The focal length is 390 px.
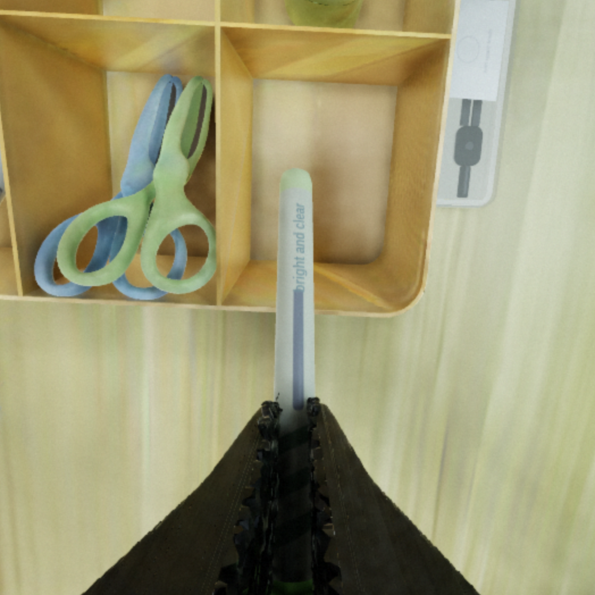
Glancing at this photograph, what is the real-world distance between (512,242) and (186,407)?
0.234 m

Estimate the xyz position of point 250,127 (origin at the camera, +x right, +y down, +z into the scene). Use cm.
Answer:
(-2.5, -9.5, 20.4)

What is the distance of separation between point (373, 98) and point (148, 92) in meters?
0.126

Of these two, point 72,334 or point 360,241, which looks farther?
point 72,334

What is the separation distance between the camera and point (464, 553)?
29.7 centimetres

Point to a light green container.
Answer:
(302,8)

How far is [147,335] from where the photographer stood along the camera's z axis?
0.256 meters

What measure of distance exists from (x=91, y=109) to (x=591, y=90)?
0.898 ft

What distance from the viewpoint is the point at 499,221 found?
22.4 cm

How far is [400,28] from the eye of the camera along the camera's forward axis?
19.2 centimetres

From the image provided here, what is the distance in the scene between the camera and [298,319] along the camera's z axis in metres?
0.101

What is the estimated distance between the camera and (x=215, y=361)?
259 mm

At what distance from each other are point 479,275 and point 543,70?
0.395ft

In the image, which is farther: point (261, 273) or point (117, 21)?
point (261, 273)

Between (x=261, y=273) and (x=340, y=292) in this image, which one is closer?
(x=340, y=292)

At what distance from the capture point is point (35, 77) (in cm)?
15.5

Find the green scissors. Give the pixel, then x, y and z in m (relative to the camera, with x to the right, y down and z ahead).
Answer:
(177, 134), at (-0.057, -0.079, 0.179)

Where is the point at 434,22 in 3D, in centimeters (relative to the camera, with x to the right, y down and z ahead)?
(5.6, -11.2, 14.3)

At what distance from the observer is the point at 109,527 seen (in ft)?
0.989
